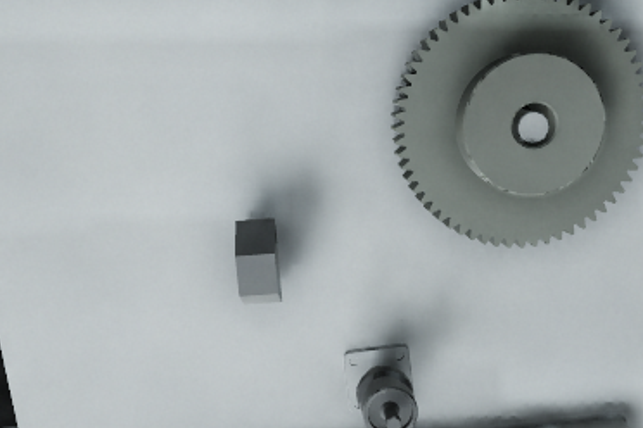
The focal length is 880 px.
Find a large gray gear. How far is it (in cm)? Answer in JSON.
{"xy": [515, 40], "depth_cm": 21.2}
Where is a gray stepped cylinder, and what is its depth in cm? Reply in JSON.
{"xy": [374, 389], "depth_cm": 21.7}
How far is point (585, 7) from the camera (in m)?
0.210
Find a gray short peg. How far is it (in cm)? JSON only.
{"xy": [256, 273], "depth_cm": 20.8}
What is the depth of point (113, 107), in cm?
22.4
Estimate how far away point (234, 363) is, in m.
0.241
